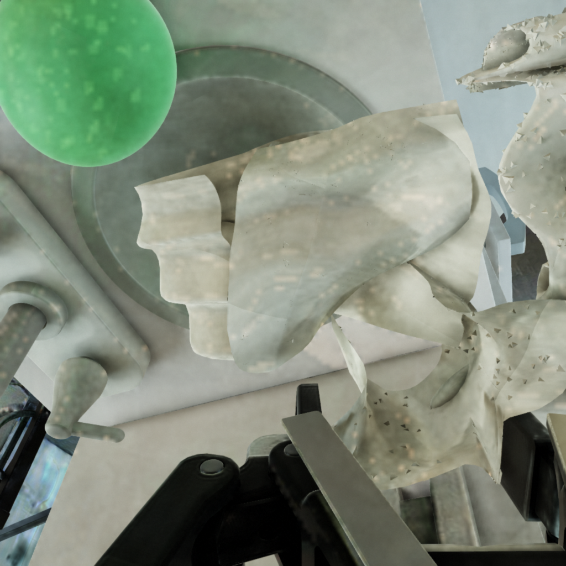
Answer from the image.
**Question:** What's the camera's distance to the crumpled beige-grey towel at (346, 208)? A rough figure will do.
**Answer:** Around 15 centimetres.

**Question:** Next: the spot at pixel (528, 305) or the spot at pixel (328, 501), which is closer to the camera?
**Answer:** The spot at pixel (328, 501).

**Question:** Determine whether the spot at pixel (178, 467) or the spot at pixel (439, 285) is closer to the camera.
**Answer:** The spot at pixel (178, 467).

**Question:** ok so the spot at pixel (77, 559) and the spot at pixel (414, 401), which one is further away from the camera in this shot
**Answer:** The spot at pixel (77, 559).

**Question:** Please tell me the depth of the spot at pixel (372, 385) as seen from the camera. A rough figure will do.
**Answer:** Around 19 centimetres.

